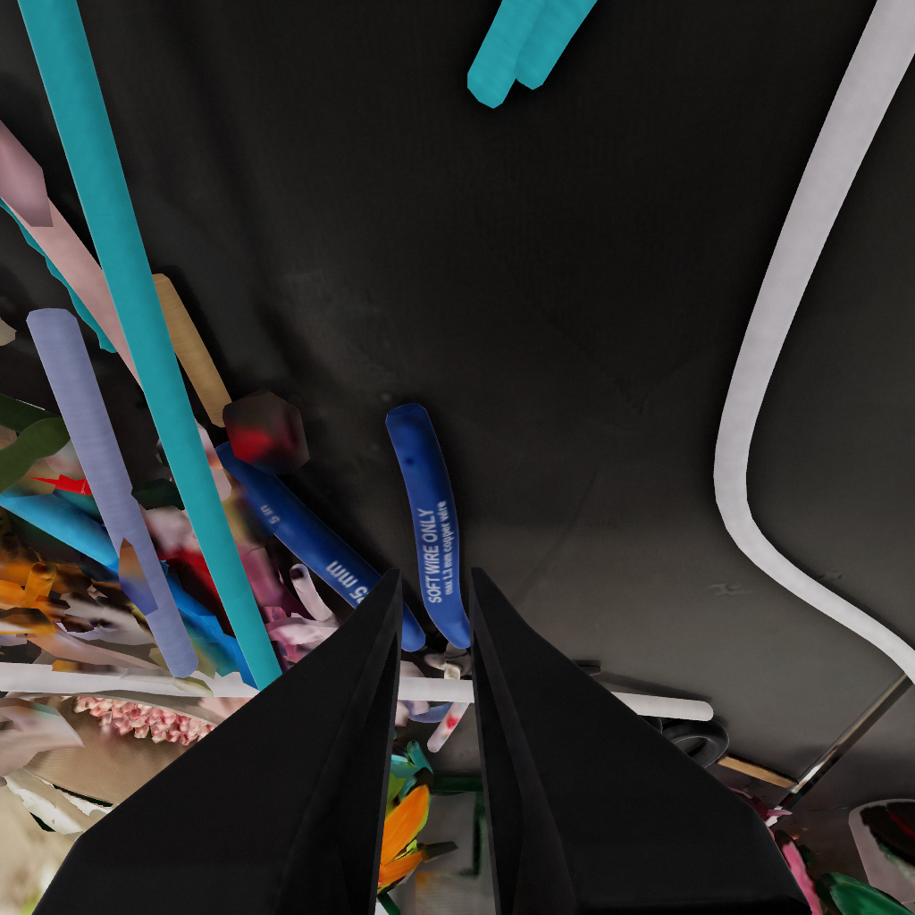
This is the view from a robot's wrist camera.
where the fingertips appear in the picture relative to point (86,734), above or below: above
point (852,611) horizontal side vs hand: right
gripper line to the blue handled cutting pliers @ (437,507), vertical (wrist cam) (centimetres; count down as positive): -1.5
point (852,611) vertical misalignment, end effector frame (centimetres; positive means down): +2.6
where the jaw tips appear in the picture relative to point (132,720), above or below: above
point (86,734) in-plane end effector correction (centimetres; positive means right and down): (-14.5, +10.3)
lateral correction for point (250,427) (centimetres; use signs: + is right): -4.3
